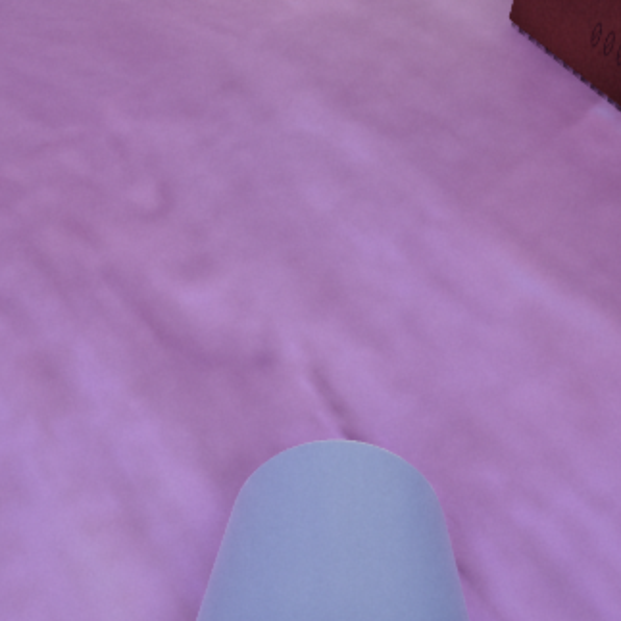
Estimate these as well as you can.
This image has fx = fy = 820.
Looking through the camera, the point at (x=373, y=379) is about 5.2 inches away.
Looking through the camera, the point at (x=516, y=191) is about 7.1 inches away.
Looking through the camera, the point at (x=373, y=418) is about 4.9 inches away.
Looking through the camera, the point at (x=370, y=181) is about 7.0 inches away.
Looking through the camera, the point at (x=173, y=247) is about 6.1 inches away.
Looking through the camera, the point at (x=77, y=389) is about 4.9 inches away.
